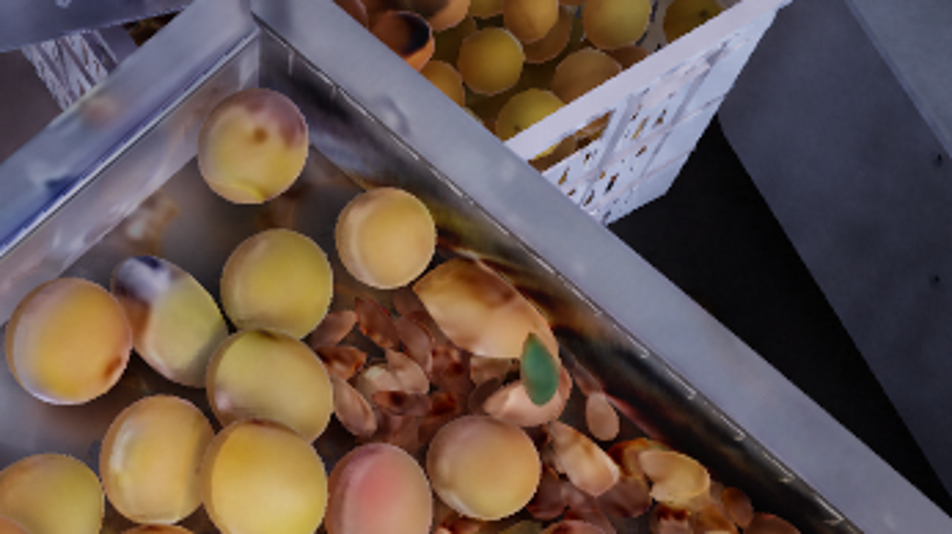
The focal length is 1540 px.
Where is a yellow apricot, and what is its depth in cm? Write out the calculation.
Pixel: (246, 152)
Edges: (253, 88), (253, 203)
Span in pixels = 203 − 88 = 115 px
True span ≈ 4.2 cm
Distance = focal length × true span / span in pixels = 1540 × 4.2 / 115 = 56.2 cm
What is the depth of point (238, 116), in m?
0.553
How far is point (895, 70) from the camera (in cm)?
81.2
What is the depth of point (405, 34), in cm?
84.7
